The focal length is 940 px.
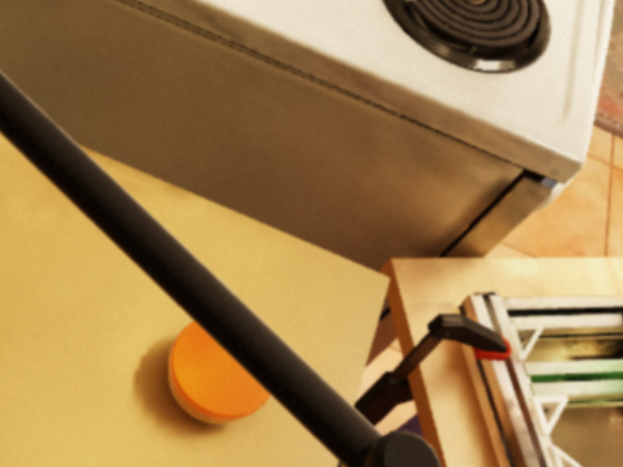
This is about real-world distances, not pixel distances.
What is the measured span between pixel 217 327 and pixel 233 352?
1.3 centimetres

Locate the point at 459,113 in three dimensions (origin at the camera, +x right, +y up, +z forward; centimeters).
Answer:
(13.4, 11.1, 91.1)

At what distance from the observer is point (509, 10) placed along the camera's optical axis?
1.002 metres

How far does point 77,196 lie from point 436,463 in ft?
0.654

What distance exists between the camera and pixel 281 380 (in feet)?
1.366

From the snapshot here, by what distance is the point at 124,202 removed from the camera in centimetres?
42.6

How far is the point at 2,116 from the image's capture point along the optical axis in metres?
0.428

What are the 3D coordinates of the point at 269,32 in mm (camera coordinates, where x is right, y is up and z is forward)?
(-41, 186, 880)

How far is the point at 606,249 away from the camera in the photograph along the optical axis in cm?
221.9

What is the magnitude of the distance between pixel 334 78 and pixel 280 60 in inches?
2.15

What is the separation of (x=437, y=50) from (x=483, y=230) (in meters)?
0.204

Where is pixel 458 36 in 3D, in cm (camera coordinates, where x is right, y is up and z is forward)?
(13.8, 19.1, 95.5)

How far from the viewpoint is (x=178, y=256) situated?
0.423m

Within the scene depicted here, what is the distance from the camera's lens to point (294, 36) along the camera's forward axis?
88.3 cm

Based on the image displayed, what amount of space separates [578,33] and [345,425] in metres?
0.728

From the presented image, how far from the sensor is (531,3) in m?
1.017

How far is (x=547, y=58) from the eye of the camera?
100.1 cm
